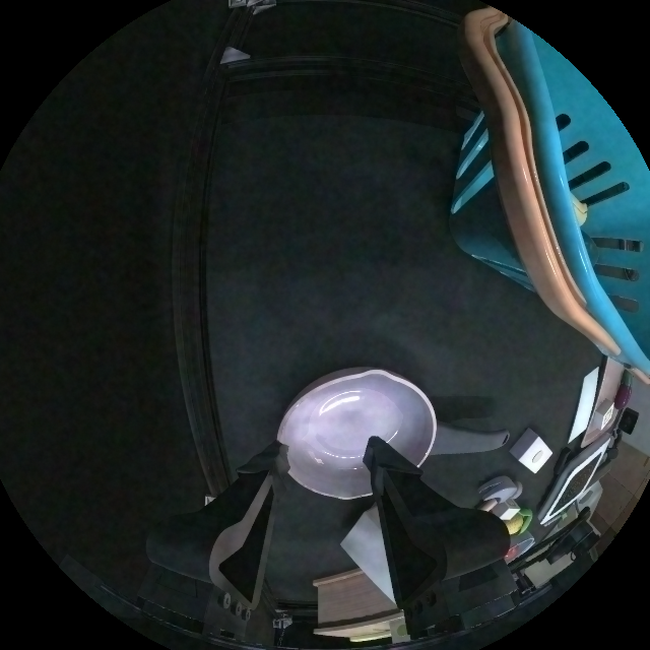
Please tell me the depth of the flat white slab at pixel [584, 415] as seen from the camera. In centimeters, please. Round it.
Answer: 20 cm
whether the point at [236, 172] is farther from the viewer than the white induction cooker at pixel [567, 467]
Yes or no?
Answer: No
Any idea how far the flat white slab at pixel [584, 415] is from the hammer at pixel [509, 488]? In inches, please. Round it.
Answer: 7 in
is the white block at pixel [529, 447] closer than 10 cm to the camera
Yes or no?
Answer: No
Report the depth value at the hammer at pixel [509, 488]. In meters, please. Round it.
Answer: 0.19 m
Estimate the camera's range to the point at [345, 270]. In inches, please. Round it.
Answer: 7 in
